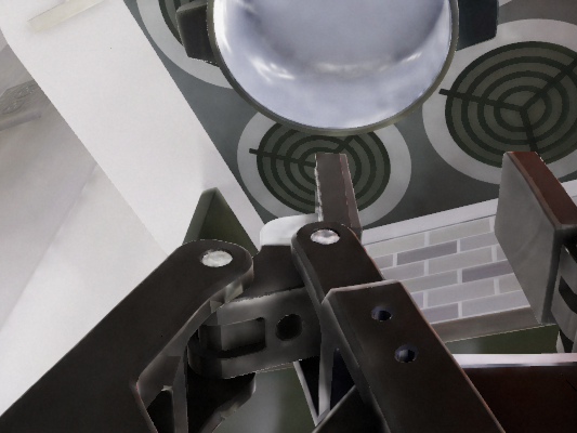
Can you measure the spot at pixel 563,376 to the spot at pixel 400,38?
1. 35.3 centimeters
2. 18.8 centimeters
3. 124.7 centimeters
4. 66.3 centimeters
1.
From the spot at pixel 410,427, how far is the spot at pixel 217,397?
1. 2.4 centimeters
2. 5.1 centimeters
2.
Give the 3D distance separating the spot at pixel 525,412 and the spot at pixel 345,406.
1. 4.3 centimeters
2. 2.2 centimeters
3. 0.5 centimeters
4. 1.1 centimeters
2.
Determine whether the spot at pixel 525,412 is positioned farther from the camera than the spot at pixel 217,397.
1. No
2. Yes
1.
What's the distance from my viewpoint to the spot at pixel 317,109?
1. 5.3 centimeters
2. 21.0 centimeters
3. 10.6 centimeters
4. 41.6 centimeters
4.
What's the z-distance of the spot at pixel 410,427 from the camera?
1. 7.9 centimeters
2. 16.4 centimeters
3. 34.1 centimeters
1.
If I'm looking through this camera, how far away is the spot at pixel 563,376?
1. 20.7 centimeters
2. 9.6 centimeters
3. 44.4 centimeters
2.
